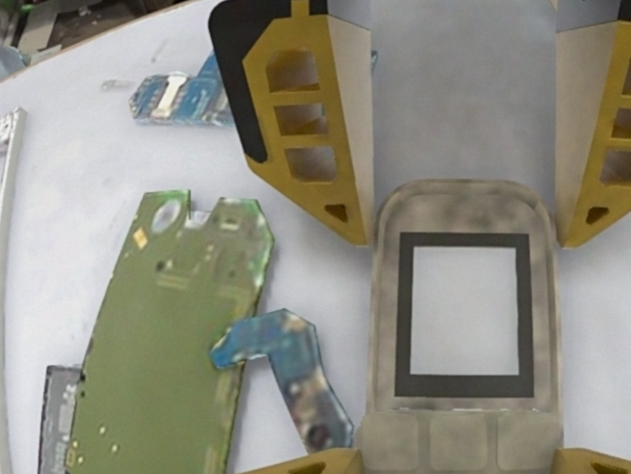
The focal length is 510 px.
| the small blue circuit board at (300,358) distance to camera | 13 centimetres |
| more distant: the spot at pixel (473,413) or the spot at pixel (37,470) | the spot at pixel (37,470) |
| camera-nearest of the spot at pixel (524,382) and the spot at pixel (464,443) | the spot at pixel (464,443) |
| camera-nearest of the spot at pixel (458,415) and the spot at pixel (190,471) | the spot at pixel (458,415) |
